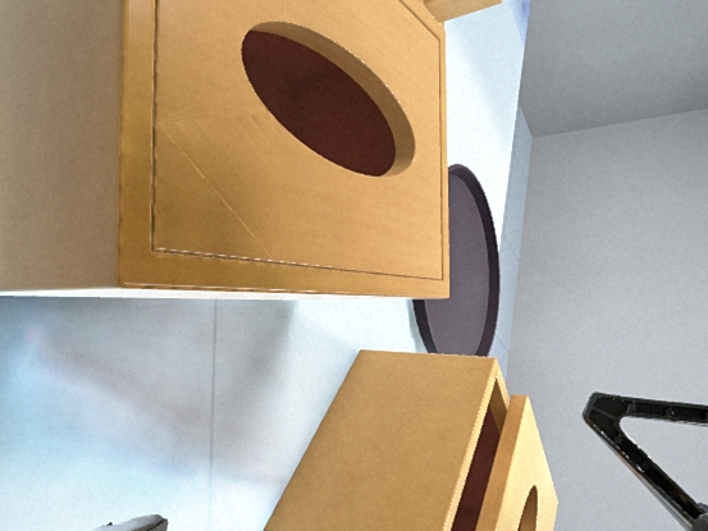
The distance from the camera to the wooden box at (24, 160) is 5 inches.
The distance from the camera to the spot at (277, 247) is 6 inches.
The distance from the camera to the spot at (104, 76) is 4 inches.
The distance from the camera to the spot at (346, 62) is 7 inches.
